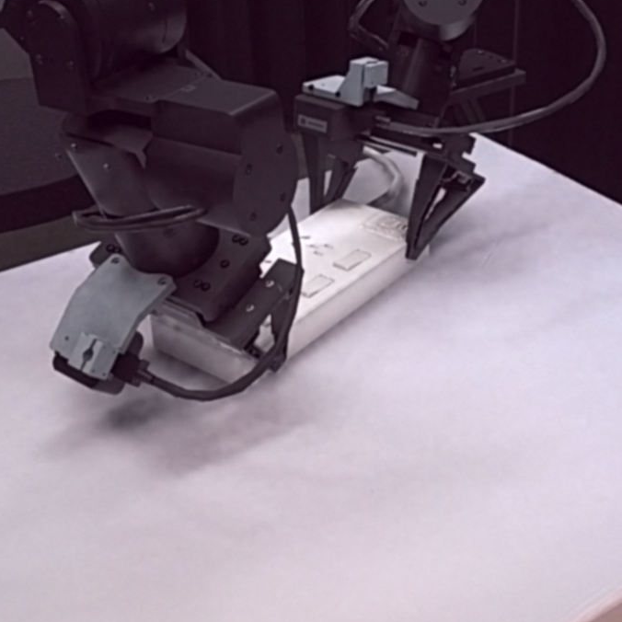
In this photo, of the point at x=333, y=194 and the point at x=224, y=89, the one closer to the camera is the point at x=224, y=89.
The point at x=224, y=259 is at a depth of 25 inches.
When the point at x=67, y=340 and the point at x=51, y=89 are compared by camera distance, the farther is the point at x=67, y=340.
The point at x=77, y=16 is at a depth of 20 inches.
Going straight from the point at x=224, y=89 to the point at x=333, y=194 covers 13 inches.
